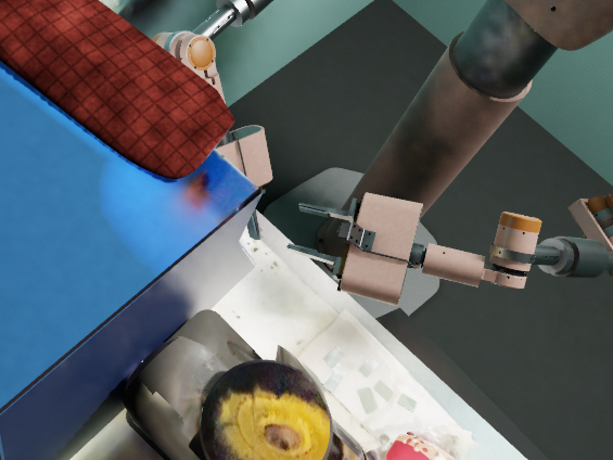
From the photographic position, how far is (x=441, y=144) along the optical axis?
1.578m

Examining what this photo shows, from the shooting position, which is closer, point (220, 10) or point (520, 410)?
point (220, 10)

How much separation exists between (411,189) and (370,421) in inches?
27.67

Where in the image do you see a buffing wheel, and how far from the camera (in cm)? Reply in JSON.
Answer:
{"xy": [246, 412], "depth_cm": 77.9}

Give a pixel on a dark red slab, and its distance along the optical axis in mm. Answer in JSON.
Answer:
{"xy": [86, 61], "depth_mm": 716}

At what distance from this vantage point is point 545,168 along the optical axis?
254.5cm

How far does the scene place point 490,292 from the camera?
7.358 ft

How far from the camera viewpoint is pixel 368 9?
2.661 meters

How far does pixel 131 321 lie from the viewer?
69.5 cm

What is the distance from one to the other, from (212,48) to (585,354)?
5.301ft

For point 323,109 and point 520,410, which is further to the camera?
point 323,109

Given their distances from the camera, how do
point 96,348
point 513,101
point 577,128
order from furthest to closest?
point 577,128 → point 513,101 → point 96,348

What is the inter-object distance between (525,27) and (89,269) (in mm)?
937

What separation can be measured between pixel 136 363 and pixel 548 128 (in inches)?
82.29

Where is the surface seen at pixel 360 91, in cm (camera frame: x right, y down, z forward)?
(17.4, -44.4, 246.7)

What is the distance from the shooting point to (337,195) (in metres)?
2.220

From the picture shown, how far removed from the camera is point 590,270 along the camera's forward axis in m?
1.143

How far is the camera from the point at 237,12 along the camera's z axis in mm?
1119

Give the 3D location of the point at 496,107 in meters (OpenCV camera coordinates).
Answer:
(0.360, -0.232, 1.463)
